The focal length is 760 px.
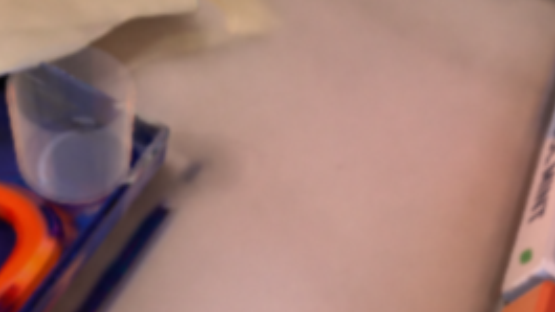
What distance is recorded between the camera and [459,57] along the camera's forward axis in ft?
0.606

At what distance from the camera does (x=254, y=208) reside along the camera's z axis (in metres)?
0.146

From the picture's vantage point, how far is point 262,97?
16.3 centimetres

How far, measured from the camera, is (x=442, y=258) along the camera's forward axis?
14.9cm

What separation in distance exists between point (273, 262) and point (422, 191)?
38 mm

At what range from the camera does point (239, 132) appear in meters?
0.156

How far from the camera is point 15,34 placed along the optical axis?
14.4cm

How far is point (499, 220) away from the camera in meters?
0.158

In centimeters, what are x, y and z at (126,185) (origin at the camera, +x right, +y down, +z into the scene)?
(-2.6, 0.5, 13.1)

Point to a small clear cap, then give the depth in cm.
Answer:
(78,164), 12.2 cm

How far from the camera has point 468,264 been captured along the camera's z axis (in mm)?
149

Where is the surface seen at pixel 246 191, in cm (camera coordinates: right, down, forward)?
(-0.6, 0.7, 14.8)

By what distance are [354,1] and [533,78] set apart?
4.7 cm

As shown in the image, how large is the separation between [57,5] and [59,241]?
0.052 metres
